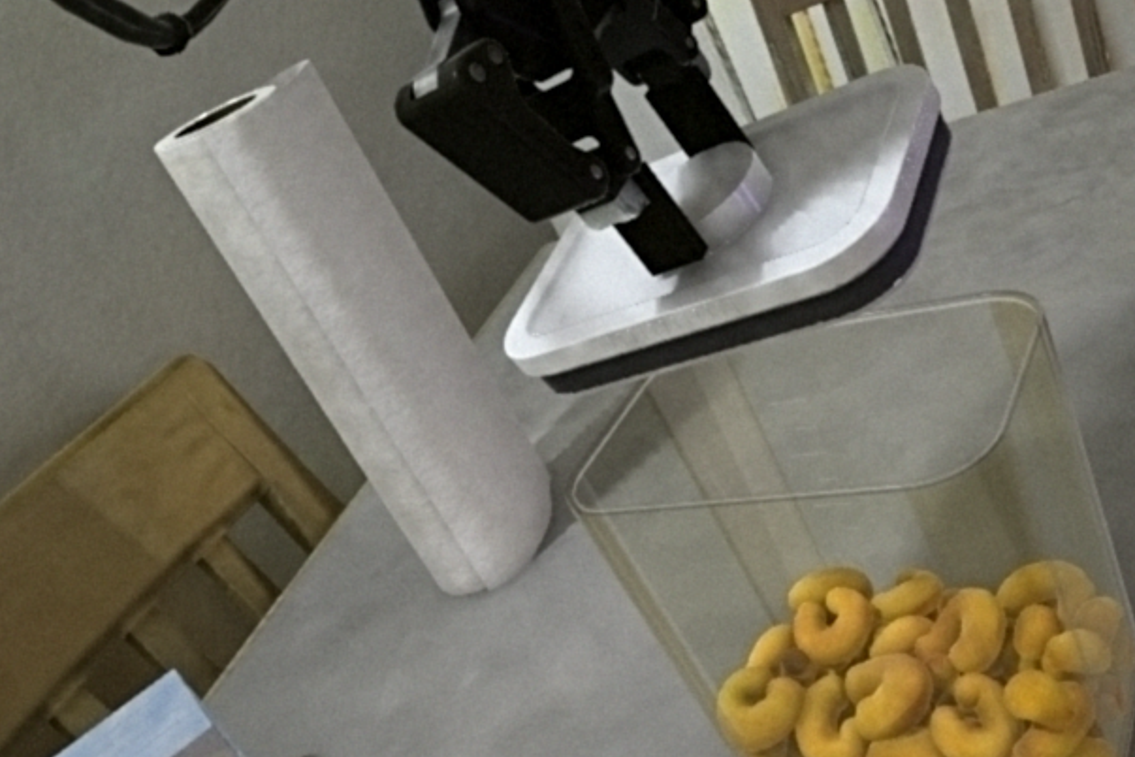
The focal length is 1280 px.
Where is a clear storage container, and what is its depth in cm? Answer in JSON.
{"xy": [949, 528], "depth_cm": 36.1}
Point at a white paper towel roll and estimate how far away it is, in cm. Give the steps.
Pixel: (418, 403)
Edge pixels: (230, 101), (507, 579)
Size in pixels = sqrt((507 - 230)^2 + (579 - 101)^2) = 552 px
Actual size: about 28.3 cm
Depth = focal length * actual size / size in pixels = 1280 * 28.3 / 552 = 65.6 cm
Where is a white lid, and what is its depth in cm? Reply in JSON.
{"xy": [799, 253], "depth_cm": 37.5}
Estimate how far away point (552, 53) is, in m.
0.37
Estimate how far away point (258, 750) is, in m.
0.66
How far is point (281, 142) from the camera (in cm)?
60.0
